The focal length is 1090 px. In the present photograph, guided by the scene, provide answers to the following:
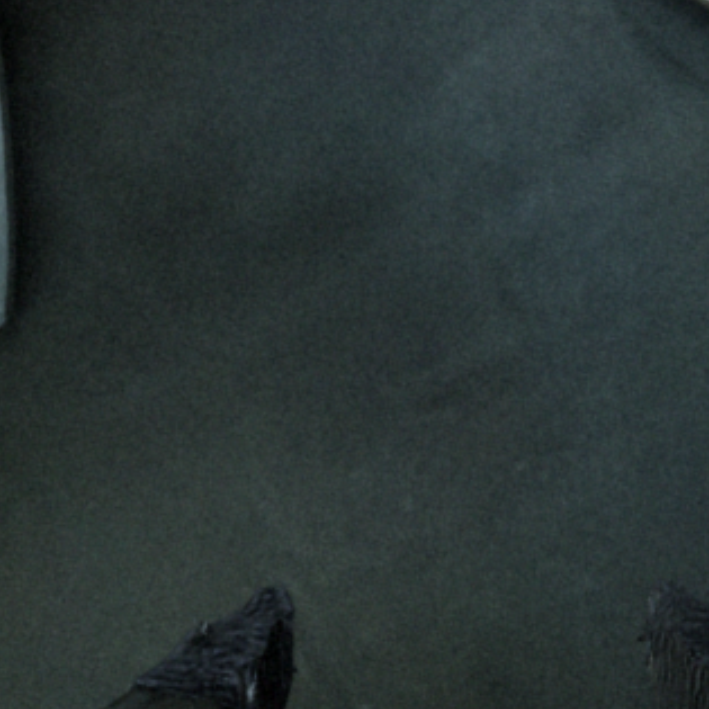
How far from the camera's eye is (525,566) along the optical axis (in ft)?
0.888

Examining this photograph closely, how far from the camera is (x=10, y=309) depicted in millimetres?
263

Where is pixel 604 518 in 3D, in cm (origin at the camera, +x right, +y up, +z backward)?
(6.3, -4.1, -26.7)

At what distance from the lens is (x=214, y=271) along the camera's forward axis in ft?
0.855

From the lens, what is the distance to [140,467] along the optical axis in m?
0.273

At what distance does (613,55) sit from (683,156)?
2.8 cm

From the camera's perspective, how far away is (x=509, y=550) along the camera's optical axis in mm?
270

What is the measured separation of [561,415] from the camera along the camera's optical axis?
0.858 ft

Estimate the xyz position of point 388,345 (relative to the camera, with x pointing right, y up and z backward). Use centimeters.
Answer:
(0.8, 0.2, -26.1)

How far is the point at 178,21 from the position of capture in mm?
249

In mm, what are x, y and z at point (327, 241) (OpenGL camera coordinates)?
(-6, 26, -257)

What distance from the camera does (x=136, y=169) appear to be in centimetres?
25.7

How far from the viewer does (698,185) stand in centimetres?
24.8
